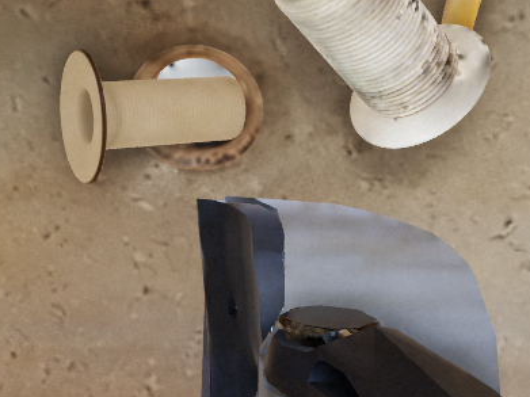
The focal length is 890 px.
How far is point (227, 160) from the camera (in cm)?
40.3
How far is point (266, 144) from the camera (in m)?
0.396
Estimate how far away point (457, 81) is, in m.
0.323
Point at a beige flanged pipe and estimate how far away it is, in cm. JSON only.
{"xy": [159, 102], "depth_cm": 37.2}
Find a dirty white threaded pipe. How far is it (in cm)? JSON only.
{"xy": [346, 4], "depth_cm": 29.2}
